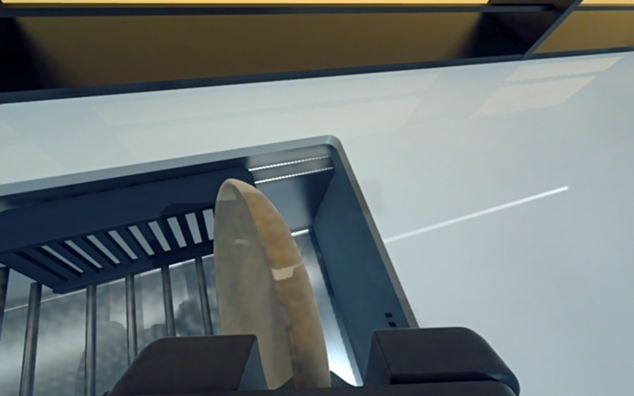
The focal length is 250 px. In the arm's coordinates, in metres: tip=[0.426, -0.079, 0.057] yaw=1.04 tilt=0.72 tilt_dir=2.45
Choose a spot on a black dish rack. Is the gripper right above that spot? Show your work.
Black dish rack: at (169, 194)
Going straight down, the gripper lands at: (298, 358)
Gap right in the picture ≈ -0.123 m
Gap up in the picture ≈ 0.138 m
Picture right, in the arm's axes = (cos(yaw), sin(yaw)) = (cos(1.04), sin(1.04)) = (0.506, 0.862)
Picture up, in the arm's axes = (-sin(yaw), cos(yaw)) = (-0.862, 0.506)
Move = gap right * picture right + gap up * picture up = -0.123 * (0.506, 0.862) + 0.138 * (-0.862, 0.506) = (-0.181, -0.036) m
Target = tip + move = (0.426, -0.079) + (-0.181, -0.036) = (0.245, -0.115) m
Length of the move = sqrt((-0.181)^2 + (-0.036)^2) = 0.185 m
Lined up (within 0.02 m)? 0.185 >= 0.02, so no
